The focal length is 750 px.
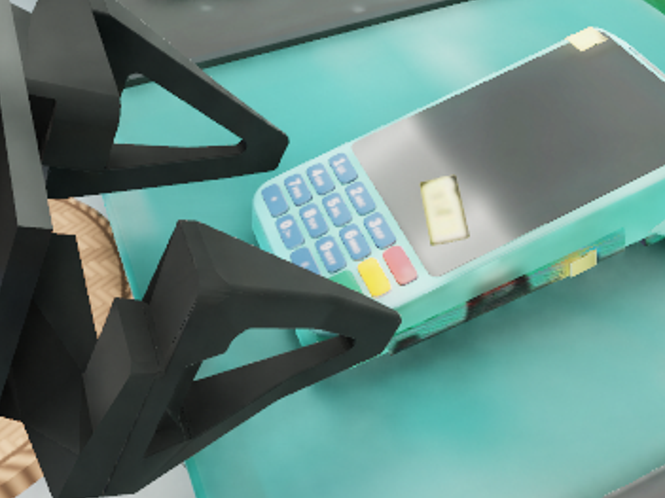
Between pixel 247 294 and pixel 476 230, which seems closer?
pixel 247 294

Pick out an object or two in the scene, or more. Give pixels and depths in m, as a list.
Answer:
- teal payment terminal (540,177): 0.228 m

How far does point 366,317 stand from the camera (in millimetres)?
192

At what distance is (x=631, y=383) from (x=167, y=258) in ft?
0.493

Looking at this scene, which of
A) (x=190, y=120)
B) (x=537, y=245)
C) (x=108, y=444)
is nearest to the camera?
(x=108, y=444)

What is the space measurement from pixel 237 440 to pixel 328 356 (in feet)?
0.150

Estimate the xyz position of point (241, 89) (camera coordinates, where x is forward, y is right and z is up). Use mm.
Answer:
(347, -41, 73)

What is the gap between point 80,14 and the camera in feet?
0.698

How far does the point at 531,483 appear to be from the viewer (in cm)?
20.7

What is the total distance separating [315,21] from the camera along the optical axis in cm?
37.8

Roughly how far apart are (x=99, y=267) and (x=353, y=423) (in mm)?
492

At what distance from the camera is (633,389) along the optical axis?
22.5 cm

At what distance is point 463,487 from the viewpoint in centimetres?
20.8

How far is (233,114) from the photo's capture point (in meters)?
0.252

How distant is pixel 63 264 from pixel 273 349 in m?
0.074

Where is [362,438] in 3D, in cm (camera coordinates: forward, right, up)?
(22.1, 0.9, -5.5)

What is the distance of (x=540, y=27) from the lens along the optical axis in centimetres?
37.4

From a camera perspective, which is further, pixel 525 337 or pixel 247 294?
pixel 525 337
